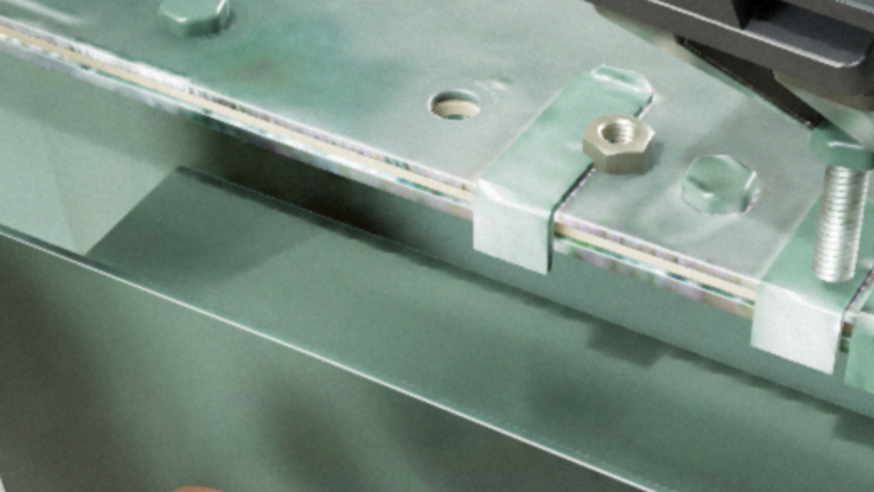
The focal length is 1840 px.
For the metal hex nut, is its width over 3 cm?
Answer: No
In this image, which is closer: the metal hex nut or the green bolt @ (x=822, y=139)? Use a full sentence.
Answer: The metal hex nut and the green bolt @ (x=822, y=139) differ in depth, and the closer of them is the green bolt.
